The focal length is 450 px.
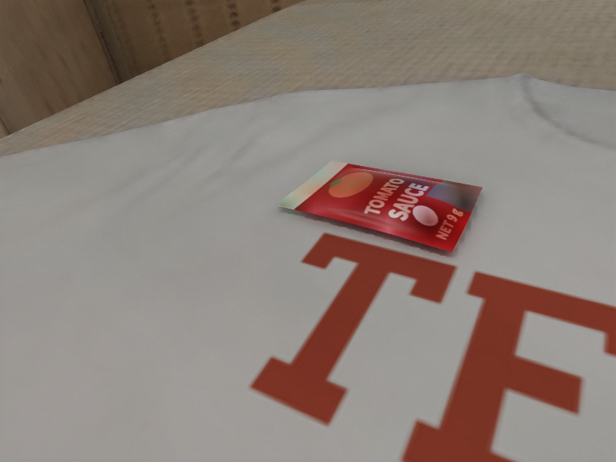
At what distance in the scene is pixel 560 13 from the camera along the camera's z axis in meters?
0.35

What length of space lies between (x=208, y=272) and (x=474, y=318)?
0.08 m

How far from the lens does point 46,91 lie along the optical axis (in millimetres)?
435

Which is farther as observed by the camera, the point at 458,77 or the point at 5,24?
the point at 5,24

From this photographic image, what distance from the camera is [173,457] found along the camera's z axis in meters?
0.10

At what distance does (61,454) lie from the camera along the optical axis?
0.10 metres

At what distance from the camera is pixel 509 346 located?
111mm

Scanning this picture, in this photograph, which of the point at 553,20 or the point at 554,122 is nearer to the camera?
the point at 554,122

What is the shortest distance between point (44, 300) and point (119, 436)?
0.218 feet

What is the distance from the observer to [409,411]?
0.333 ft

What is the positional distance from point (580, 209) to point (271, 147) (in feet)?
0.44

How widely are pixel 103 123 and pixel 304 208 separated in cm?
18.6

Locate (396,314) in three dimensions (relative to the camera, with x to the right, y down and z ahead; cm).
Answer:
(2.4, 2.3, 12.5)

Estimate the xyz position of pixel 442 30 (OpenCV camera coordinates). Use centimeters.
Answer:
(10.5, -15.6, 35.3)

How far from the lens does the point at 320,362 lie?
115 millimetres

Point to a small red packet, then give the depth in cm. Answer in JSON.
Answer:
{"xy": [398, 215], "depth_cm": 15.1}

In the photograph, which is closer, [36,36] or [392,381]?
[392,381]

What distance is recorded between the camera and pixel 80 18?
2.114 ft
